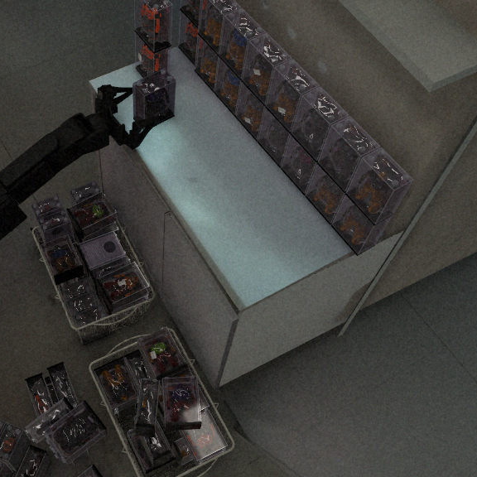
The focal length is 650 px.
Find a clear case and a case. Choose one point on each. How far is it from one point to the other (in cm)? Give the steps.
Clear case: pixel (177, 402), depth ≈ 153.8 cm
Case: pixel (116, 295), depth ≈ 170.0 cm
Offset in the image plane ≈ 28.4 cm
Depth offset = 170.0 − 153.8 = 16.2 cm
Total distance = √(offset in the image plane² + depth offset²) = √(28.4² + 16.2²) = 32.7 cm
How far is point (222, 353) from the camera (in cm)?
147.1
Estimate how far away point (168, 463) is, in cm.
164.3
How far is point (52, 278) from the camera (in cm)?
178.3
